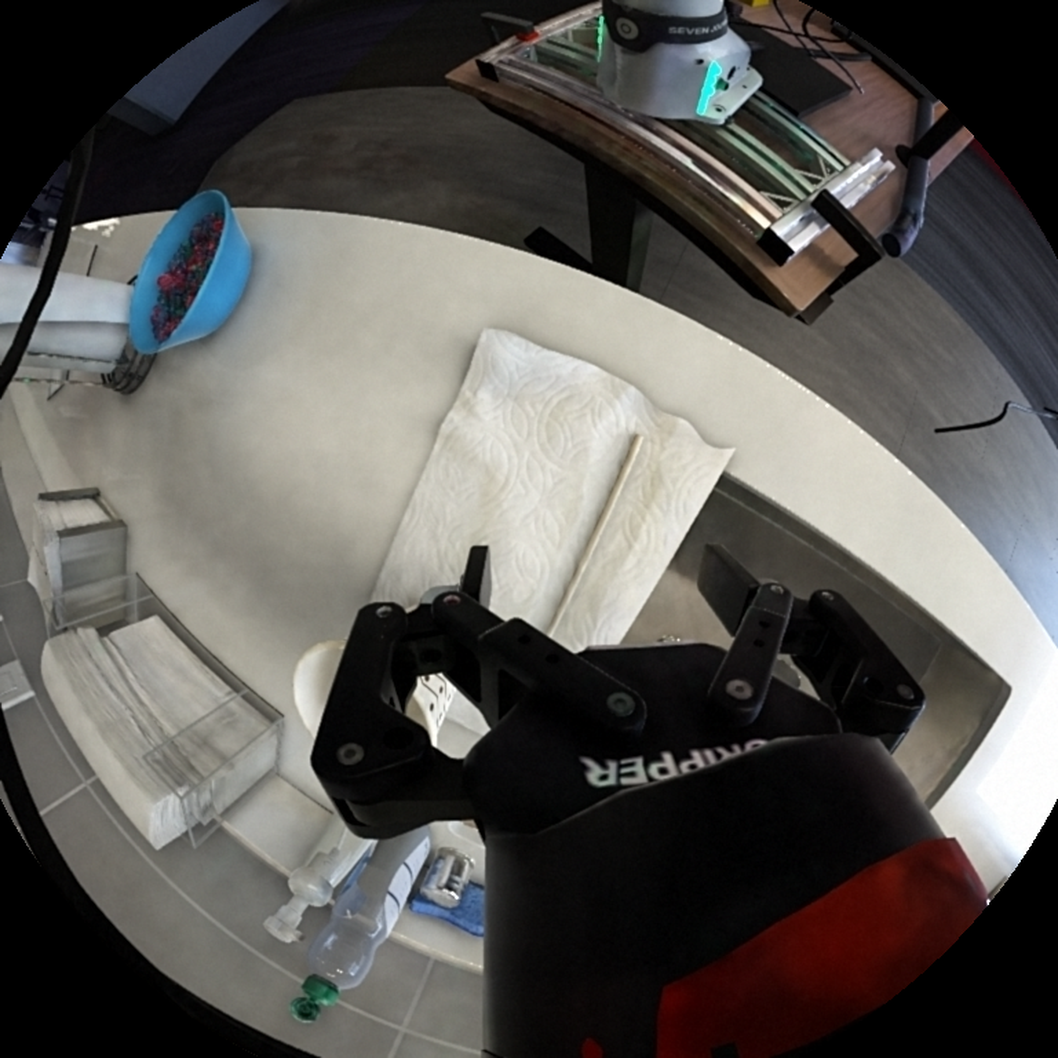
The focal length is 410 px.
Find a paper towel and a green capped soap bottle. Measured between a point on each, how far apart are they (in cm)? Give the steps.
Paper towel: at (537, 442), depth ≈ 26.1 cm
Green capped soap bottle: at (345, 931), depth ≈ 18.8 cm
Offset in the image plane ≈ 40.8 cm
Depth offset = 26.1 - 18.8 = 7.3 cm
Straight-line distance = √(offset in the image plane² + depth offset²) = √(40.8² + 7.3²) = 41.4 cm
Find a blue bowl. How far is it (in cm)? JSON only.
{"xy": [227, 277], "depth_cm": 24.9}
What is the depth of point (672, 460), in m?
0.250
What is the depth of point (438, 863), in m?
0.316
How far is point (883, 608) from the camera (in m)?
0.388
